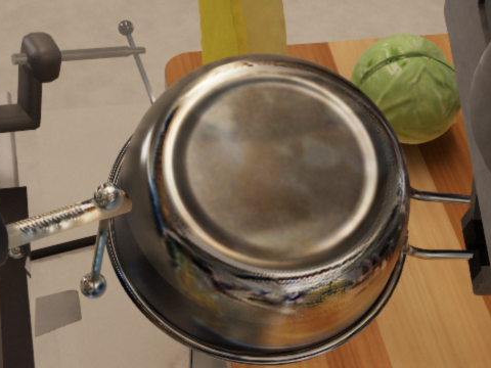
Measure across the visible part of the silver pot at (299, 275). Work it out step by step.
Physical size ≈ 12.2 cm
Edges: (163, 332), (380, 110)
Size in the image = √((380 - 163)² + (332 - 110)²) = 310 px
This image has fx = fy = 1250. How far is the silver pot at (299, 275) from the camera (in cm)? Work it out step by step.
Depth = focal length × physical size / size in the image = 1250 × 12.2 / 310 = 49.2 cm
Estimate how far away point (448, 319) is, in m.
0.630
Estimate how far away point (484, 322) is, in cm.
63.0
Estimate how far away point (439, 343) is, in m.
0.618
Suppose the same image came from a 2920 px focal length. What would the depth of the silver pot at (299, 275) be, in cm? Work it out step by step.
Depth = focal length × physical size / size in the image = 2920 × 12.2 / 310 = 114.9 cm
